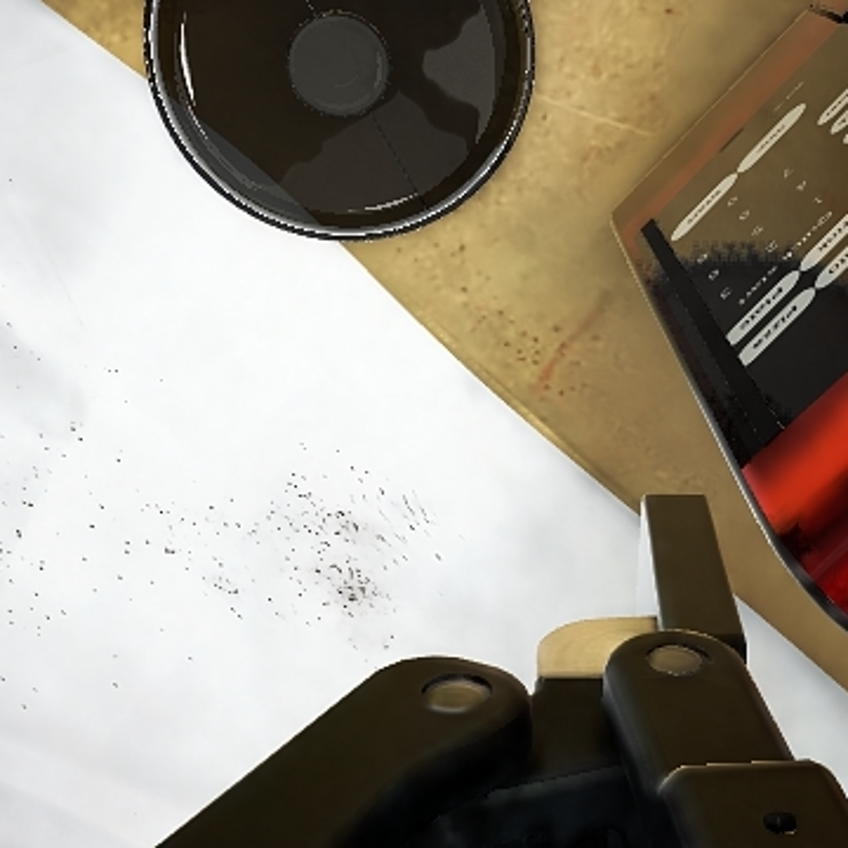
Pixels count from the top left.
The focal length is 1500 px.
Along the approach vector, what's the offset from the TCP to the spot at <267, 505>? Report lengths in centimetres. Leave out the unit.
34.8
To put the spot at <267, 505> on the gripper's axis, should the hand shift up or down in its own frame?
down
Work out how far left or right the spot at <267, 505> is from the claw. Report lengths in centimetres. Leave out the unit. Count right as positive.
-13.6
